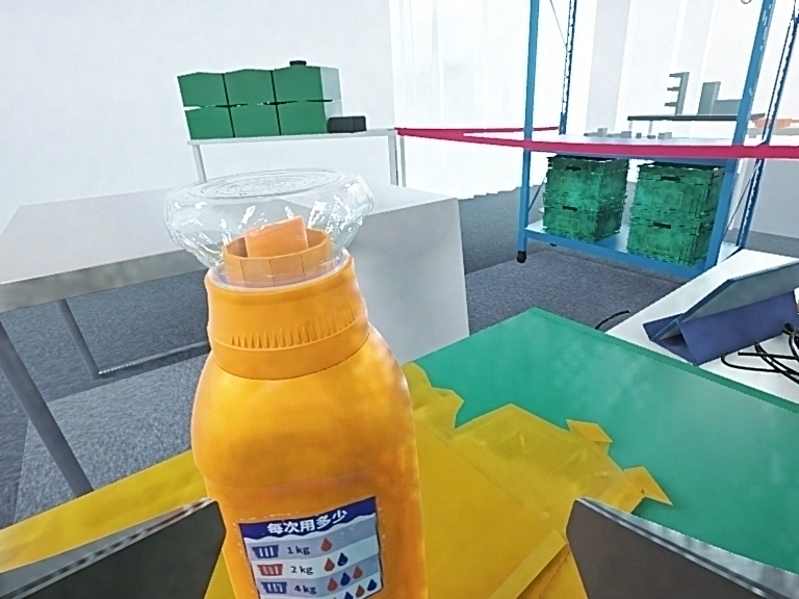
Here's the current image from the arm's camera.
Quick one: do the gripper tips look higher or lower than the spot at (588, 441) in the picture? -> In the picture, the gripper tips appear lower than the spot at (588, 441).
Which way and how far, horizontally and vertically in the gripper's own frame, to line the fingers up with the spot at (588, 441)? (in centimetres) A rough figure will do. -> To center the spot at (588, 441) on the tool axis, the gripper moves 19 cm to the right and 26 cm down.
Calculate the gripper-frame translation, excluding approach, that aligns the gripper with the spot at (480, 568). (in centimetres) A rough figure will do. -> That's 6 cm to the right and 25 cm down.
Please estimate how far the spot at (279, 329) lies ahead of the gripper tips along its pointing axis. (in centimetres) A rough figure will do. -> 5 cm in the pointing direction.
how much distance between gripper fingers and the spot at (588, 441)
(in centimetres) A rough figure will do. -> Close to 42 cm.
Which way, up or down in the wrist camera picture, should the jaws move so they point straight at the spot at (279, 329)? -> Direction: up.
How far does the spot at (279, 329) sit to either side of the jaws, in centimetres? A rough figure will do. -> That's 4 cm to the left.
